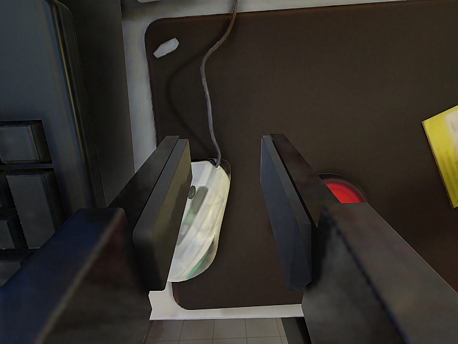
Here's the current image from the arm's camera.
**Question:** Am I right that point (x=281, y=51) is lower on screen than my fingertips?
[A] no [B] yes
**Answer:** [A] no

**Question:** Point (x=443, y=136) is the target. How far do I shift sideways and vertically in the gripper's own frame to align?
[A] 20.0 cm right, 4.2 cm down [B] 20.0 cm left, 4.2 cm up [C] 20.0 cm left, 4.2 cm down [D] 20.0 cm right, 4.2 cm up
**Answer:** [A] 20.0 cm right, 4.2 cm down

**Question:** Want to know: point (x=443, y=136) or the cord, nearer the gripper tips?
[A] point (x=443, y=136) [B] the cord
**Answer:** [B] the cord

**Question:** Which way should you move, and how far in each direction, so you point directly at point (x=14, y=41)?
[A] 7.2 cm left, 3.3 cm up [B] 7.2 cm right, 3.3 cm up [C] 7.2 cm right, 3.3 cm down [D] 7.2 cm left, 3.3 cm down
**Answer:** [A] 7.2 cm left, 3.3 cm up

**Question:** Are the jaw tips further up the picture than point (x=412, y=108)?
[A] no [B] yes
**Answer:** [A] no

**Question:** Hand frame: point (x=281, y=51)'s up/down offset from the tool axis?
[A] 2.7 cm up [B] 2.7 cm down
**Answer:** [A] 2.7 cm up

